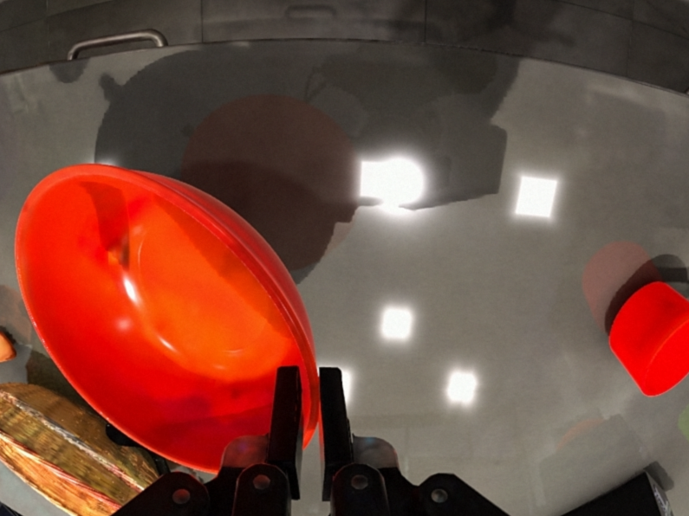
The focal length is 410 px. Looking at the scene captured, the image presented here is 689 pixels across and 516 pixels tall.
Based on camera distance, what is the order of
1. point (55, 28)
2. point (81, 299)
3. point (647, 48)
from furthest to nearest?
point (55, 28)
point (647, 48)
point (81, 299)

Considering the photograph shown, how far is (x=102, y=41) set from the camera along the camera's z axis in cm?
25.5

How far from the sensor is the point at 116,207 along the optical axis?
0.153m

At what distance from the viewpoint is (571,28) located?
86.3 cm

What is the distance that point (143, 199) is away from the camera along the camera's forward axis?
152 millimetres

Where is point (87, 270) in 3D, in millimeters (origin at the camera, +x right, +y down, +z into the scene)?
(-120, 7, 167)

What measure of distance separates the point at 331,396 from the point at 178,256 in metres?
0.098

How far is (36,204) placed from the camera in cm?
12.0

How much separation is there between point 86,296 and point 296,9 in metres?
1.005

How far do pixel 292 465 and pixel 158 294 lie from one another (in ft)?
0.408

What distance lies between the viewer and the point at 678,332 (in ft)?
0.637

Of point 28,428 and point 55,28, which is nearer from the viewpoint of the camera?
point 28,428

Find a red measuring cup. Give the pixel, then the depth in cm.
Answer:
(651,338), 17.1 cm

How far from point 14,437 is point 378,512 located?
322mm

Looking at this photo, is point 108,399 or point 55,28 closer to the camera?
point 108,399

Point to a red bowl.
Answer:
(187, 274)

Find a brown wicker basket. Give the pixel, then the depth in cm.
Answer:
(79, 434), 27.0 cm

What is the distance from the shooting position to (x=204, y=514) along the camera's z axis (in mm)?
76

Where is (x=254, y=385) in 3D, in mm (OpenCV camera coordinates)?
(-40, 59, 180)

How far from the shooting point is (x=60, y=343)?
6.29 inches
